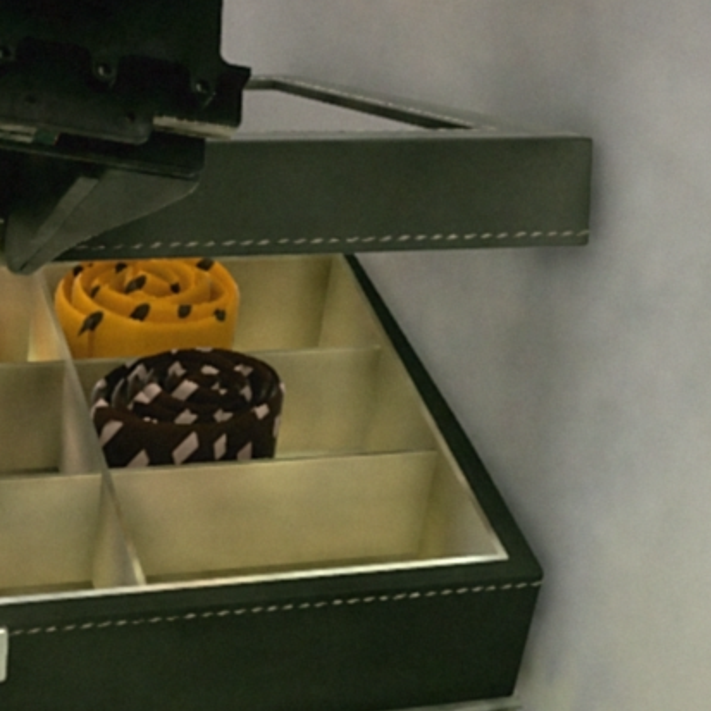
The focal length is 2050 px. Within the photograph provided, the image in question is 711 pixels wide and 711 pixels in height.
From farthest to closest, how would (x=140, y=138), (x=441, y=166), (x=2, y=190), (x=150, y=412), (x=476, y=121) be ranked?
1. (x=150, y=412)
2. (x=476, y=121)
3. (x=441, y=166)
4. (x=2, y=190)
5. (x=140, y=138)

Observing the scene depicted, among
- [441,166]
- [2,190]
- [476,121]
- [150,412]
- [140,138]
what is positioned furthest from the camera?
[150,412]

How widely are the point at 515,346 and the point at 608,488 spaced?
6.7cm

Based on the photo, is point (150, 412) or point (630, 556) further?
point (150, 412)

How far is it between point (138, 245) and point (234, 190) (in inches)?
1.11

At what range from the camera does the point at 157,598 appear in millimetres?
558

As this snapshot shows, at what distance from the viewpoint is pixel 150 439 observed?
619mm

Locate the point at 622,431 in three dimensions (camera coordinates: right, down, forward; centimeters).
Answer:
(7.1, 2.0, 54.6)

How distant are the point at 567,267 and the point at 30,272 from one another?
0.158 meters

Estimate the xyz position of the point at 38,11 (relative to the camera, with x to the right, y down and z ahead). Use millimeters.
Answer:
(-62, -67, 406)

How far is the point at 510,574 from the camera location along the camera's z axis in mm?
589

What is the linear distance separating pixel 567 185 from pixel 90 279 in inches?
7.74

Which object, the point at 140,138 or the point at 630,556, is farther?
the point at 630,556

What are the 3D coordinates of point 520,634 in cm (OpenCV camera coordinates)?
(4.9, 8.2, 60.3)

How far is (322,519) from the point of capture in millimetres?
642

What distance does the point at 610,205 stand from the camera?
1.783 feet

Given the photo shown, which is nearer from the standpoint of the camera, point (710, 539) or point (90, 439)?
point (710, 539)

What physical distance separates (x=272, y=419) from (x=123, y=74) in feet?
0.767

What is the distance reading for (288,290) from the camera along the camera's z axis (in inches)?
28.82

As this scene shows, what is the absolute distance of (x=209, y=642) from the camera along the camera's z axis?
567mm

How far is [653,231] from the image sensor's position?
1.714 ft

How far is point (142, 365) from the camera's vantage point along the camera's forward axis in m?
0.635

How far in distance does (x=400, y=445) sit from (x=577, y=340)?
0.394ft
